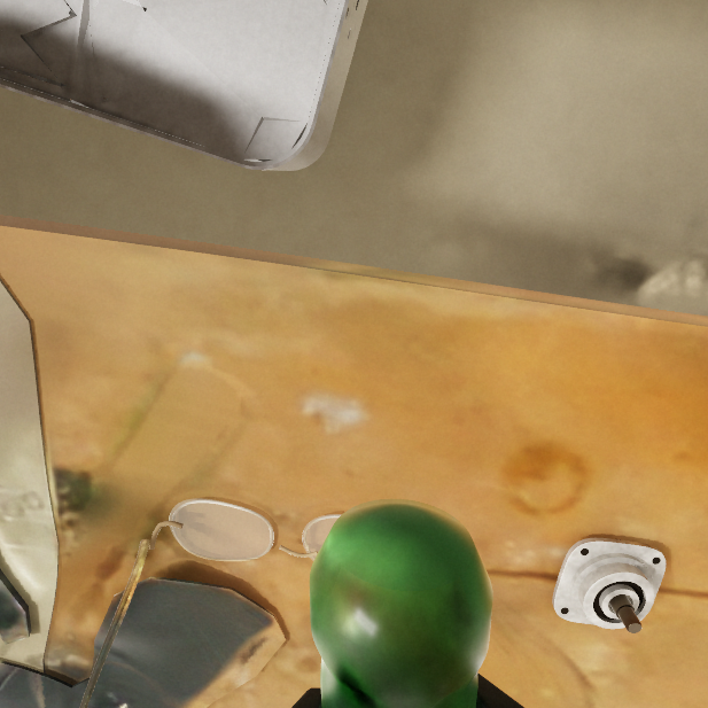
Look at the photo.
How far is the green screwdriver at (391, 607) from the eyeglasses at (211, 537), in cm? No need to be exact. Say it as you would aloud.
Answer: twenty-four centimetres
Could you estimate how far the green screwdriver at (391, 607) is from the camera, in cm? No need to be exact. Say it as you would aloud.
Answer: seven centimetres
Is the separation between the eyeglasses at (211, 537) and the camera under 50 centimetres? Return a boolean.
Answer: true
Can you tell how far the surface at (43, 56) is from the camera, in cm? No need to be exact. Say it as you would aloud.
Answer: forty centimetres
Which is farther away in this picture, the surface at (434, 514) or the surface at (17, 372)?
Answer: the surface at (17, 372)
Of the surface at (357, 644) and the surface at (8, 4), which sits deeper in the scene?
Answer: the surface at (8, 4)
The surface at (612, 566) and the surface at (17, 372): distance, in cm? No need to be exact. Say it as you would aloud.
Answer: thirty-two centimetres
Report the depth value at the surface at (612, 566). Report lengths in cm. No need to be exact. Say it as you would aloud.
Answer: twenty-eight centimetres
